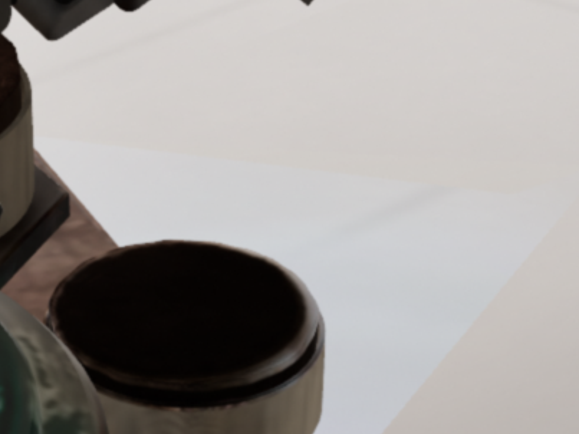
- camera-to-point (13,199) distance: 32.9 in.
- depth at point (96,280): 39.9 in.
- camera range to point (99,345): 38.6 in.
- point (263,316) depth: 39.2 in.
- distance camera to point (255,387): 38.2 in.
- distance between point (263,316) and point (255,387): 1.3 in.
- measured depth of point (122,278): 40.0 in.
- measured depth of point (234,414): 38.2 in.
